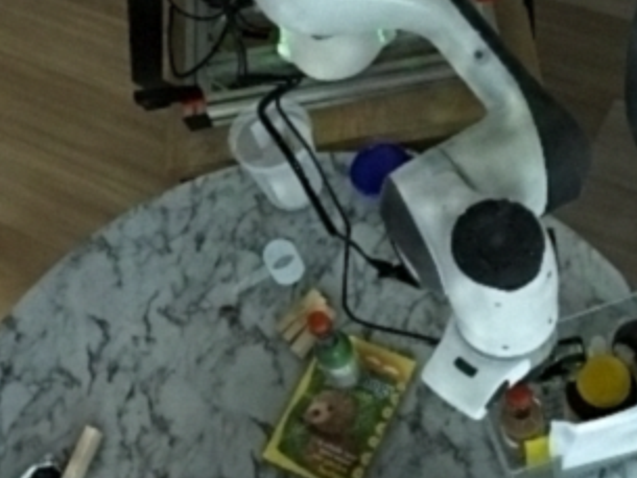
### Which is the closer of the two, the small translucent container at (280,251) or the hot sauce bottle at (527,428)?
the hot sauce bottle

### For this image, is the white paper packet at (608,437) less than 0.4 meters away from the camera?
no

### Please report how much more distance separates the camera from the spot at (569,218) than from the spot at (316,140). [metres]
0.64 meters

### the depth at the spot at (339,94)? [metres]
1.46 meters

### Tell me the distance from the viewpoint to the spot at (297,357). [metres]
1.26 meters

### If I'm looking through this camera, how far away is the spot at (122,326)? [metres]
1.35 meters

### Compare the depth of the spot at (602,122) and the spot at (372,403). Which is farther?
the spot at (602,122)

